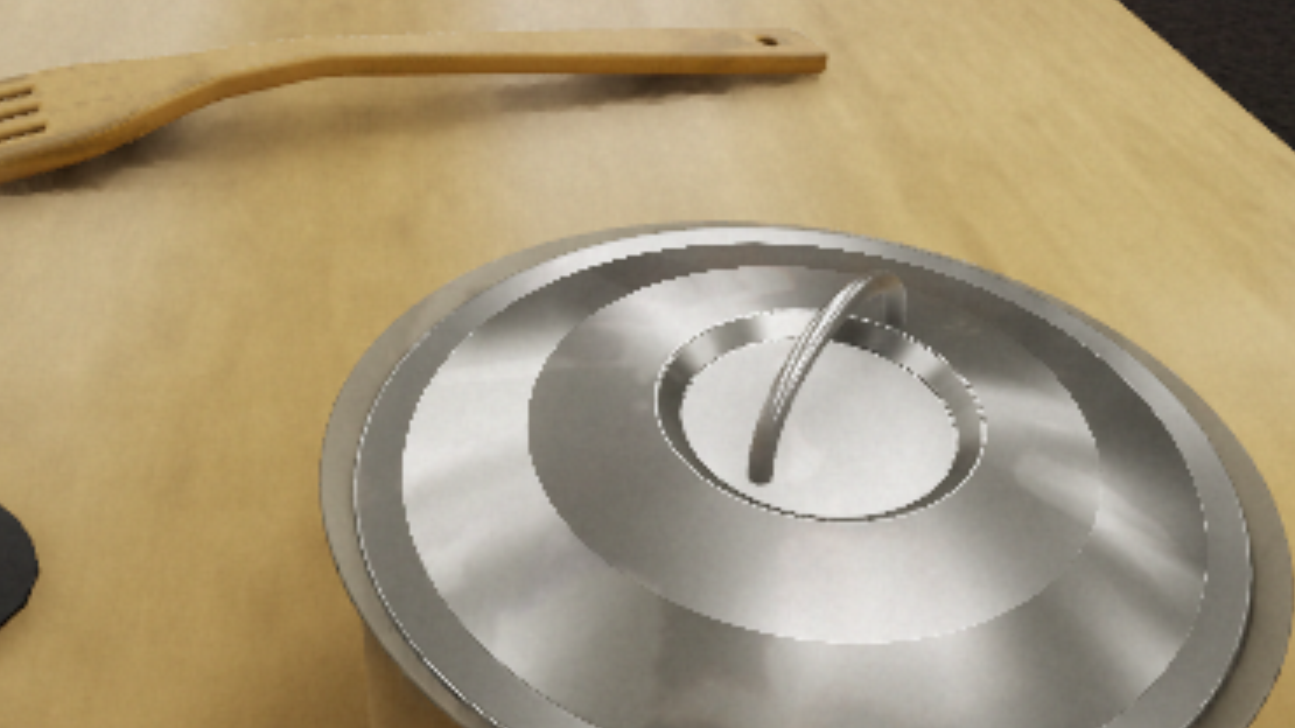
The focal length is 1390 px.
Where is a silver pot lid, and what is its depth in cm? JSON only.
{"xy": [554, 498], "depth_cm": 15.6}
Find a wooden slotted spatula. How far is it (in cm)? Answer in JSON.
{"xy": [96, 103], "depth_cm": 33.5}
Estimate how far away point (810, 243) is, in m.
0.22
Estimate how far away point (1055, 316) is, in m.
0.21
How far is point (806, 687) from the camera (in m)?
0.14
